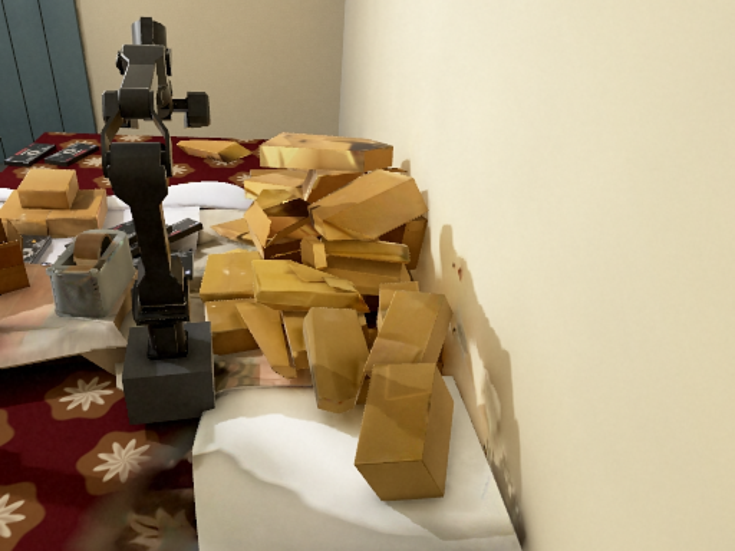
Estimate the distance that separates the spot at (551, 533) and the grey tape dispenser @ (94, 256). about 927 millimetres
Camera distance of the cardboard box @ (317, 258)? about 1189 millimetres
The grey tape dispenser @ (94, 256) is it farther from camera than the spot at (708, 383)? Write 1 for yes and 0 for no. 1
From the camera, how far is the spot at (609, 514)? about 592 millimetres
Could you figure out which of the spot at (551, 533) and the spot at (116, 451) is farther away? the spot at (116, 451)
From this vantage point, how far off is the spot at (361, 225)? about 1221 millimetres
